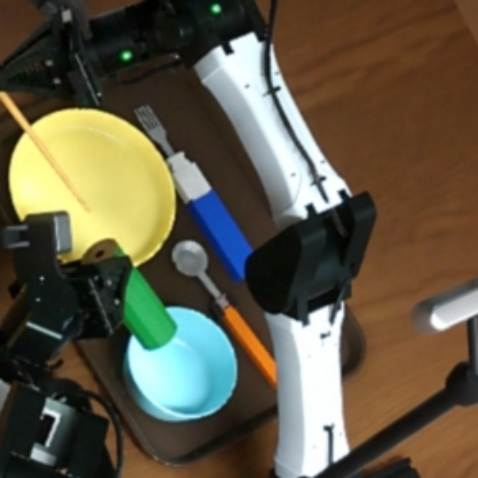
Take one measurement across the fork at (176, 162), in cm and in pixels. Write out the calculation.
Actual size ≈ 11.5 cm
Endpoints: (141, 108), (198, 196)
Size in the image = √((198 - 141)² + (196 - 108)²) = 105 px
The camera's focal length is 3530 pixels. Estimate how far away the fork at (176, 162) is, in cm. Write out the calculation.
Distance from the camera = focal length · actual size / size in the image = 3530 · 11.5 / 105 = 386.6 cm
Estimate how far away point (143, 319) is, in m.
3.50
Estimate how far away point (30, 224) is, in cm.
340.5
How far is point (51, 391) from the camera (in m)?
3.54
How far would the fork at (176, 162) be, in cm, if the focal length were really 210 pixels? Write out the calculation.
Distance from the camera = focal length · actual size / size in the image = 210 · 11.5 / 105 = 23.0 cm
